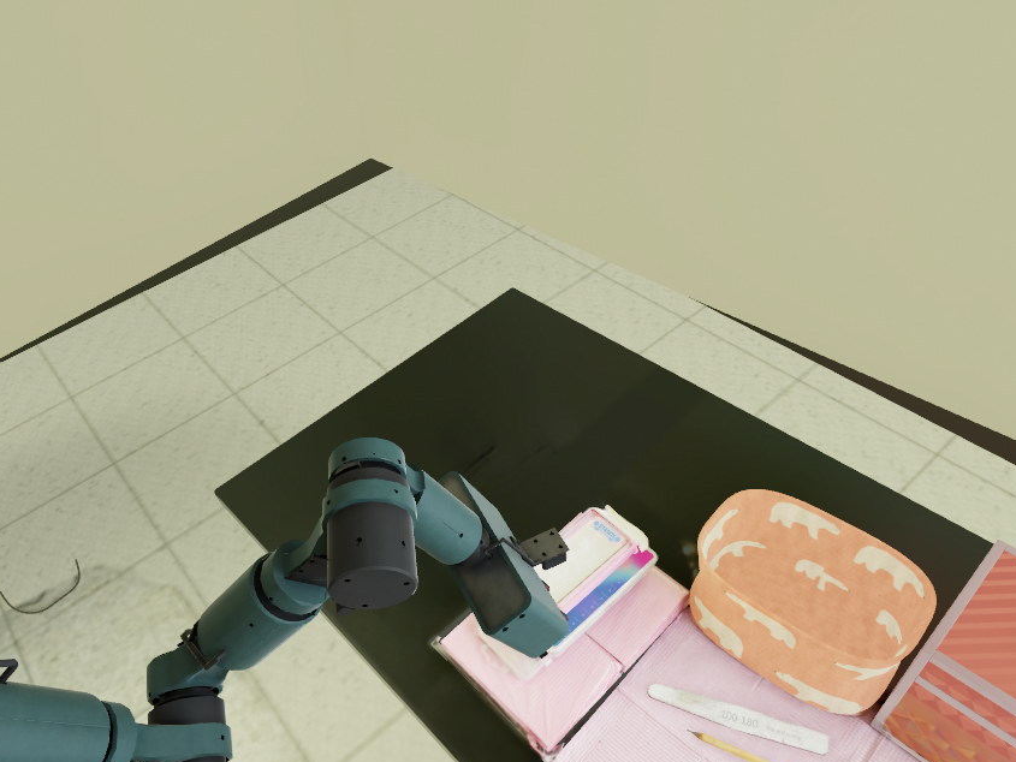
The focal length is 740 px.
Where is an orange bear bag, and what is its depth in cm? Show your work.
Position in the image: (847, 609)
Edges: (756, 671), (848, 524)
Size in pixels = √((848 − 756)² + (671 − 524)²) = 173 px
Real size ≈ 17.7 cm
Depth = focal length × real size ÷ size in pixels = 740 × 17.7 ÷ 173 = 75.7 cm
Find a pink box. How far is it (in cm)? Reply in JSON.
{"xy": [637, 539], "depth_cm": 82.0}
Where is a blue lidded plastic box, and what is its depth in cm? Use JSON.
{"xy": [589, 605], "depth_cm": 78.6}
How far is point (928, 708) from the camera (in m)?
0.652
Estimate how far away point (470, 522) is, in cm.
55.6
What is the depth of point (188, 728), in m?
0.579
